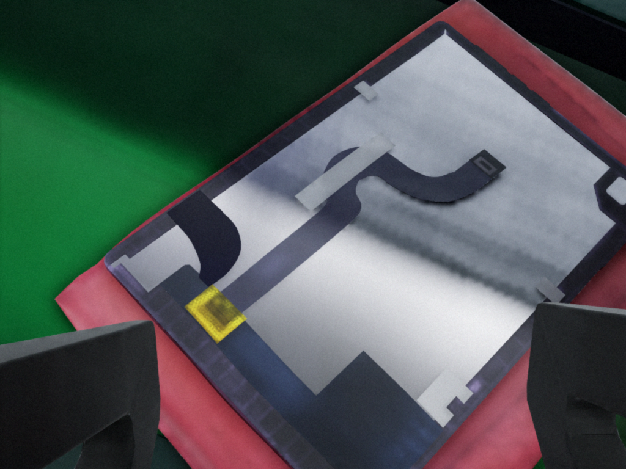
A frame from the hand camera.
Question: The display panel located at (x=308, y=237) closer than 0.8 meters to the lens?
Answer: Yes.

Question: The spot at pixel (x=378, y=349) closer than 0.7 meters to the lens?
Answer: Yes.

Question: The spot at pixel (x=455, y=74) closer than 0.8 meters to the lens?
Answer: Yes.

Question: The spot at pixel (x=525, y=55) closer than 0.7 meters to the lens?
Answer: Yes.

